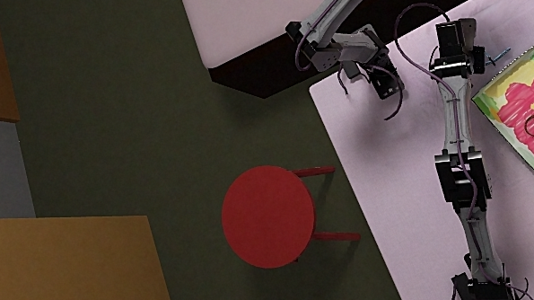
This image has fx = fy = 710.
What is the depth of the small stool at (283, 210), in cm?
221.9
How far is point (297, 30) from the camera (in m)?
1.48
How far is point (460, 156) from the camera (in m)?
1.41
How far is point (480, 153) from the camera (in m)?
1.40
